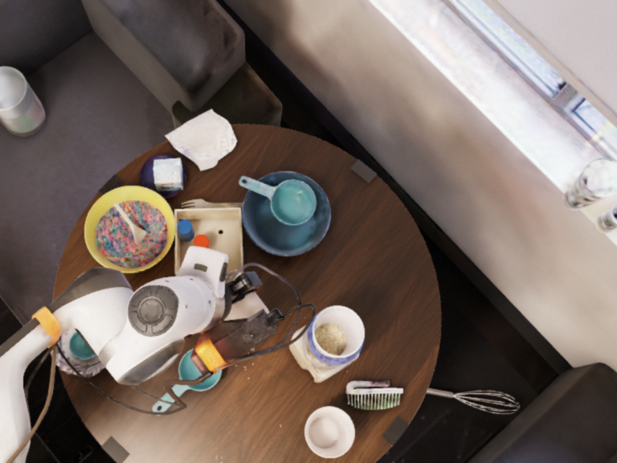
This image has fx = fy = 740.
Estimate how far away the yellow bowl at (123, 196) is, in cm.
144.7
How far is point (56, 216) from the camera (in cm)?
223.8
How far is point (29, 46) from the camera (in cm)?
224.9
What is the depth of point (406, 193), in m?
2.517
